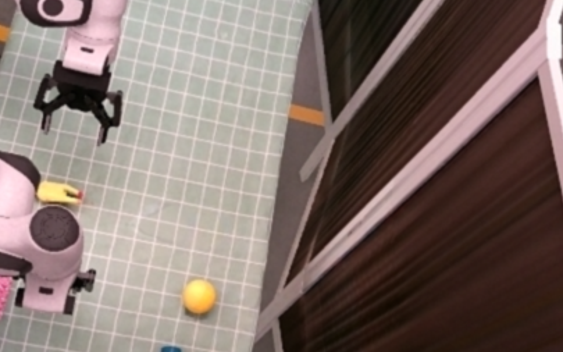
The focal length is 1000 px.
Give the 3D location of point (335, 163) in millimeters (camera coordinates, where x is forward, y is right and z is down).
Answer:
(2421, 131, -30)

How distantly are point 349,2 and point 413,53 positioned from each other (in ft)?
1.62

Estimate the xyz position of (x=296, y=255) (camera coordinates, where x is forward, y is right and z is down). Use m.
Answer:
(2.426, 0.037, 0.192)

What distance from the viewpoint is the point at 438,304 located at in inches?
57.00

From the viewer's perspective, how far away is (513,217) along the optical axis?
1211 mm

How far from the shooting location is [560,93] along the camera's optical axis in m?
1.09

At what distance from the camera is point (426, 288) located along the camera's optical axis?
4.900 feet

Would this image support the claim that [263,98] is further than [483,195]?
Yes

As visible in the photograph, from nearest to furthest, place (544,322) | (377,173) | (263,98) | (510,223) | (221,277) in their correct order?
(544,322) → (510,223) → (377,173) → (221,277) → (263,98)

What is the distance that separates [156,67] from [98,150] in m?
0.22

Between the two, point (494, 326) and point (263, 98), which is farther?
point (263, 98)

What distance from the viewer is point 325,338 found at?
2023mm

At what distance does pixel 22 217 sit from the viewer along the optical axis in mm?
1454

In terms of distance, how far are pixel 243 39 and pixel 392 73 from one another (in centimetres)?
33.0

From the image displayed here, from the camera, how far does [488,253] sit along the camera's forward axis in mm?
1283

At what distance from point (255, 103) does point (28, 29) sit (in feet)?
1.60

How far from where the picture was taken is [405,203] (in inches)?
61.81
